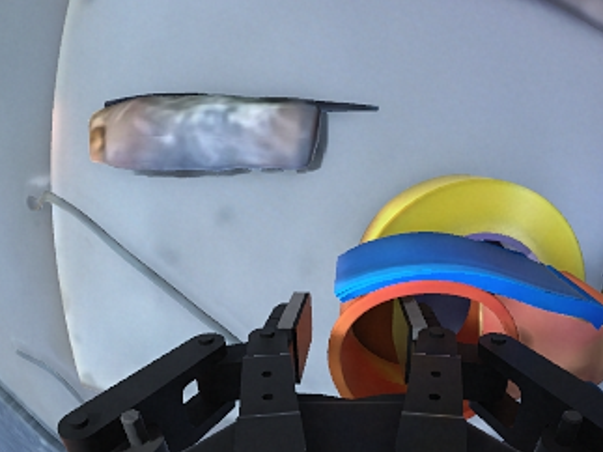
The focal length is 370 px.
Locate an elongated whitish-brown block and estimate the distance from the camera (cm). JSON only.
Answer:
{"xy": [228, 139], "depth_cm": 20.3}

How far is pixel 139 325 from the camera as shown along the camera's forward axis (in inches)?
10.00

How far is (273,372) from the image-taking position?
81mm

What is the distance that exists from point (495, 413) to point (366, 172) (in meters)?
0.15

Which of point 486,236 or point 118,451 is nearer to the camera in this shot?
point 118,451

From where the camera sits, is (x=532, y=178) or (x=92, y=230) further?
(x=92, y=230)

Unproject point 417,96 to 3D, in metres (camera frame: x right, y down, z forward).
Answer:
(0.065, -0.077, 0.200)

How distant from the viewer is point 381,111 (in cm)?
20.5

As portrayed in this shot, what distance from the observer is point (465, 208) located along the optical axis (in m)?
0.17

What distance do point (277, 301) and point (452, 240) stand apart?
4.80 inches

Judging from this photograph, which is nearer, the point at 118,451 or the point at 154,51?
the point at 118,451

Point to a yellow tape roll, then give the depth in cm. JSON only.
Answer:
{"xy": [491, 211], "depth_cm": 16.3}

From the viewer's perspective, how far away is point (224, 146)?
0.20m

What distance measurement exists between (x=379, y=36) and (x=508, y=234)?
13.4 cm

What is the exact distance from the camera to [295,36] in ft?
0.67

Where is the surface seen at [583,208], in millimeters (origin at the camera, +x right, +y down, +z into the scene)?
(185, -15, 195)

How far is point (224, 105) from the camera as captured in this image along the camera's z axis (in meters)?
0.20

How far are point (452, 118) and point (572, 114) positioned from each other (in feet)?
0.28

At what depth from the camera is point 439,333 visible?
101 millimetres
